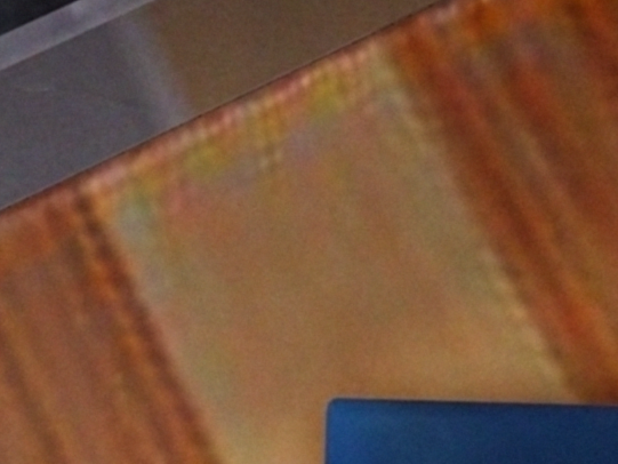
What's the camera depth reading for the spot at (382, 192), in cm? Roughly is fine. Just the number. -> 12
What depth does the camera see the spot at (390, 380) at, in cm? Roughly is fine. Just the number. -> 11
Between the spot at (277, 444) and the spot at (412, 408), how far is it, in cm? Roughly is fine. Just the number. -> 3
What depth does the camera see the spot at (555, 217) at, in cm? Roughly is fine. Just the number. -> 12
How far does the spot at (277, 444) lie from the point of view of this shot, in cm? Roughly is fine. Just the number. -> 11
